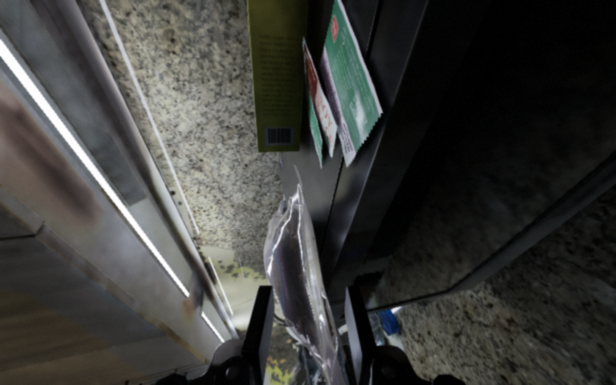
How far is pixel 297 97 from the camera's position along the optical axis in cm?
21.4

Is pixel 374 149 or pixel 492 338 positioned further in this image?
pixel 492 338

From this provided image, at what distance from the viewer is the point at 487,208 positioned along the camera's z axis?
6.71 inches

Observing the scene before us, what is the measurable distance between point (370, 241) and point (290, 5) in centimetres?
19.3

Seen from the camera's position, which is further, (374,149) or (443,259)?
(443,259)

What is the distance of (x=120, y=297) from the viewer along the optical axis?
0.354 metres

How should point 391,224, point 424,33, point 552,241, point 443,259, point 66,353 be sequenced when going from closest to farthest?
point 424,33, point 391,224, point 443,259, point 552,241, point 66,353

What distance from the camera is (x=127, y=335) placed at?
0.452 m

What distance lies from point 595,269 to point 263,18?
416 mm

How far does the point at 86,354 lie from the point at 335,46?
2.473ft

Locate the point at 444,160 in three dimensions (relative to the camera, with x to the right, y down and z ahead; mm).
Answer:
(77, -18, 121)

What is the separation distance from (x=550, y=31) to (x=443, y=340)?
21.64 inches

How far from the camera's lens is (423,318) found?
49.7 cm

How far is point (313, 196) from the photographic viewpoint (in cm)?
22.4

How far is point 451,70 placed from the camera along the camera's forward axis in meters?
0.085

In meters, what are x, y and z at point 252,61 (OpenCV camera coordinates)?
(-0.049, -0.114, 0.187)

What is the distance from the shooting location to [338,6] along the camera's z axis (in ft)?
0.409
